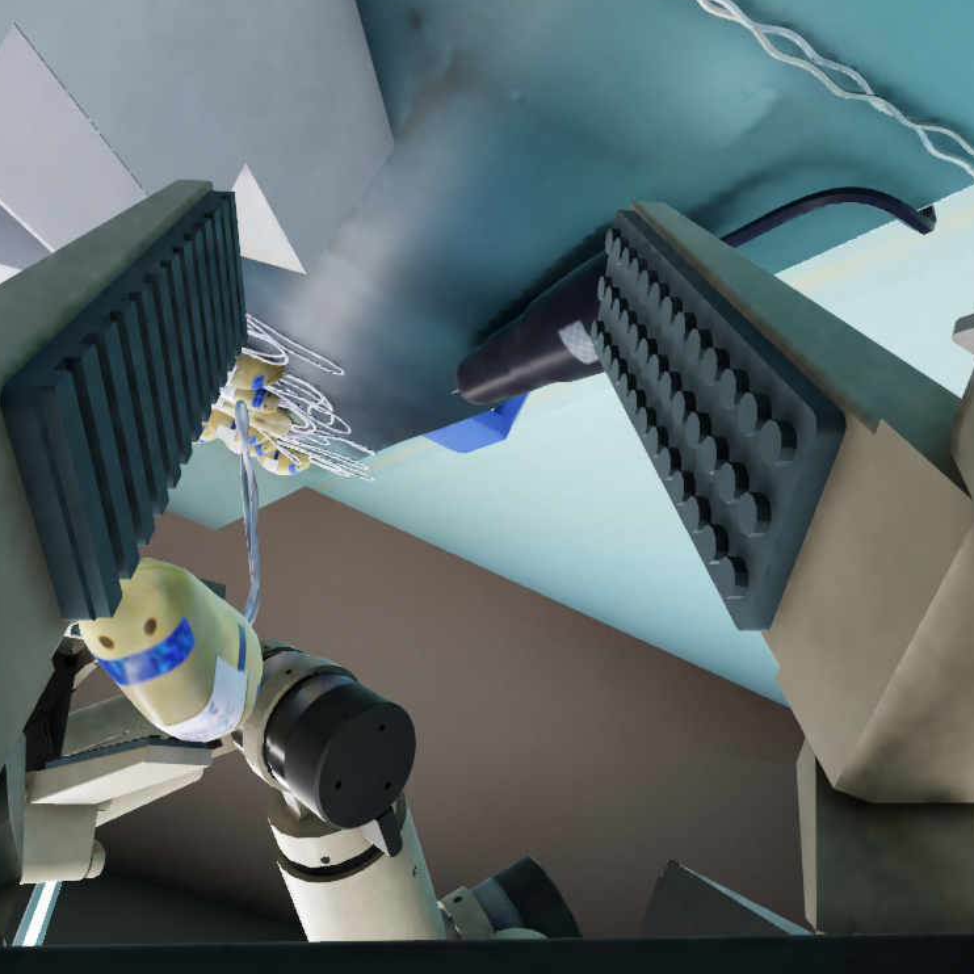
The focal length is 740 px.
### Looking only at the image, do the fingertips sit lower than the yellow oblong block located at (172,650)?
No.

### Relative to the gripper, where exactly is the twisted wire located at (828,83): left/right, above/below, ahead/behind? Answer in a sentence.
I can touch the twisted wire located at (828,83) with my fingertips by moving 11.2 cm to the right, 1.1 cm up and 12.4 cm forward.

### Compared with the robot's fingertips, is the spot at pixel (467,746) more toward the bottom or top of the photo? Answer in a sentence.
The spot at pixel (467,746) is nearer the bottom of the photo than the robot's fingertips.

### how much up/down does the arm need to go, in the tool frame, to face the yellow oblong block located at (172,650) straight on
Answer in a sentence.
From the hand camera's perspective, the yellow oblong block located at (172,650) is offset from the gripper centerline by 10.5 cm down.

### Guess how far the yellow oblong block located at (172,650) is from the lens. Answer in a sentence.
Measured from the camera, the yellow oblong block located at (172,650) is 17.9 cm away.

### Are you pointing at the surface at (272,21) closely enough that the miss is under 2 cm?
No.

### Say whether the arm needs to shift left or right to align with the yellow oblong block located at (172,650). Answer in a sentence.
To reach the yellow oblong block located at (172,650), the hand has to go left.

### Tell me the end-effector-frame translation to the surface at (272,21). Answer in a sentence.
The fingertips will meet the surface at (272,21) after a gripper-frame move of 4.2 cm to the left, 2.5 cm up and 15.5 cm forward.

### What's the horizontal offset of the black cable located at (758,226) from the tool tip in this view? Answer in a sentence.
To line the gripper up with the black cable located at (758,226), it needs to move 10.9 cm to the right.

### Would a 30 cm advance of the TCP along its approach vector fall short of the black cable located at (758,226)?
No.

